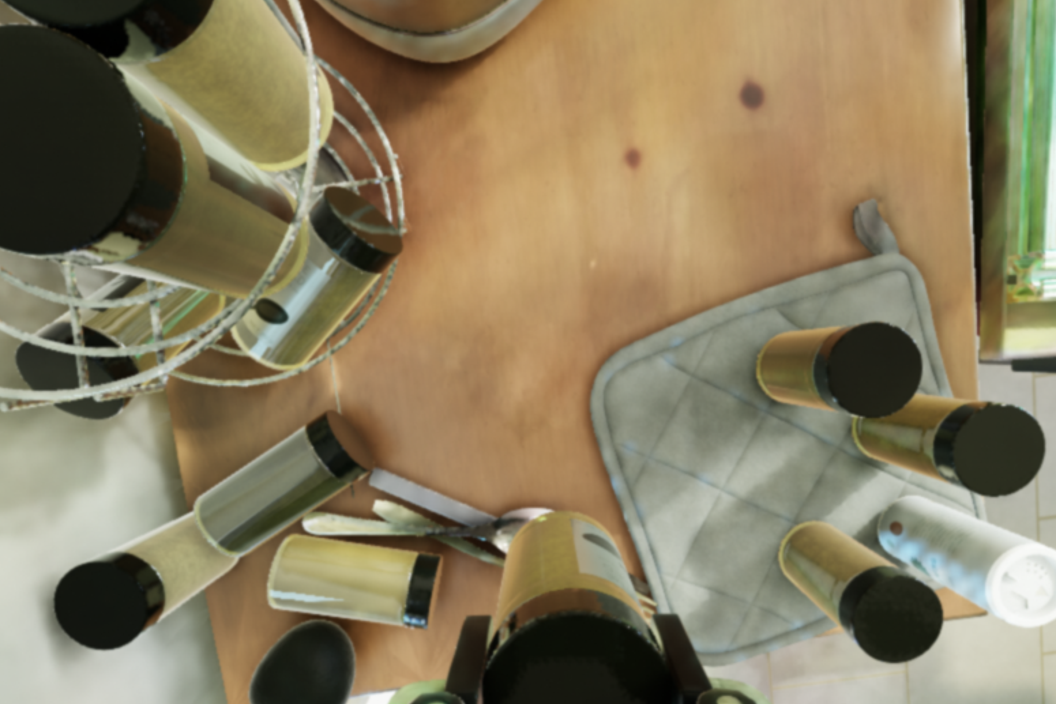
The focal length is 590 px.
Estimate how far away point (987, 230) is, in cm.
50.4
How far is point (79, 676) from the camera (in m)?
0.293
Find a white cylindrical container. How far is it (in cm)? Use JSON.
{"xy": [1011, 569], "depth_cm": 28.0}
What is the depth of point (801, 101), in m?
0.344
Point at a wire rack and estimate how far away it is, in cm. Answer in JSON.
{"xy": [331, 165], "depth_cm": 33.8}
